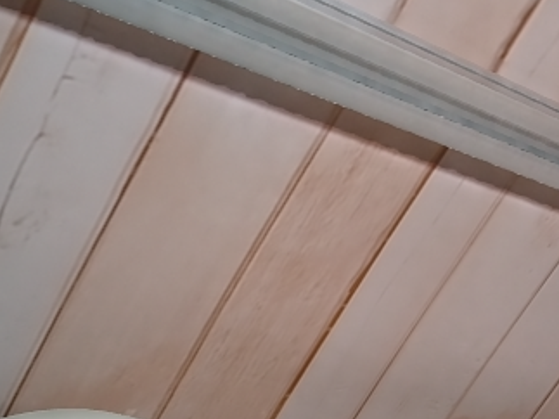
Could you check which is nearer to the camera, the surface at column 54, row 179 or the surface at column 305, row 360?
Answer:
the surface at column 54, row 179
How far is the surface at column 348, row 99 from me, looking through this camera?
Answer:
0.418 metres
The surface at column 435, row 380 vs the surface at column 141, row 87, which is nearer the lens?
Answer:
the surface at column 141, row 87
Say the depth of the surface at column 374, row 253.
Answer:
0.543 metres
